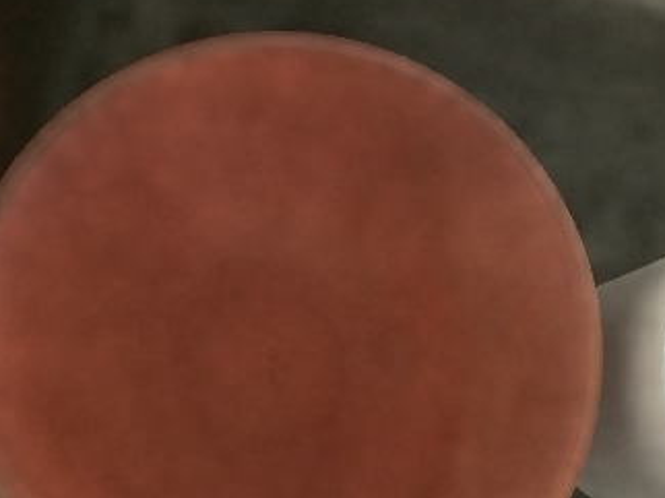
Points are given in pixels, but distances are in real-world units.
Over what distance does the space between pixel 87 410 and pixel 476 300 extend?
11.3cm

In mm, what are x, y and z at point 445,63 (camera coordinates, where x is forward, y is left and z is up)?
(303, -38, 62)

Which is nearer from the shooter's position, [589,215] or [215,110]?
[215,110]

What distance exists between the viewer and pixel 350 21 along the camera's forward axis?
0.30 m

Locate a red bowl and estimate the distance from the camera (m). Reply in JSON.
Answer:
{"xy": [308, 368], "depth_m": 0.270}

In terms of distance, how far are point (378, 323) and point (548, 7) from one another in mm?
128

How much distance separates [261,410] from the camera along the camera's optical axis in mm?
265

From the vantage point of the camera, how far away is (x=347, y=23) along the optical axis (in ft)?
0.98

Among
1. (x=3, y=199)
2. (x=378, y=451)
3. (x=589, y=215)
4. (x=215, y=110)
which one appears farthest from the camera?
(x=589, y=215)

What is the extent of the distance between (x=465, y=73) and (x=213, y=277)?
11.1cm

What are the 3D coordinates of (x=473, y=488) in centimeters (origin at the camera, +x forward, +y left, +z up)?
(23.3, -3.8, -6.5)

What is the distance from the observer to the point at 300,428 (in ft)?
0.87

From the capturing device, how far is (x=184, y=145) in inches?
9.54

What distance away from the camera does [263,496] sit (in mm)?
253

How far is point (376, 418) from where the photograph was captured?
0.27m

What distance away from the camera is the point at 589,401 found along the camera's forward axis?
0.21 meters

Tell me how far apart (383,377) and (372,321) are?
18 millimetres
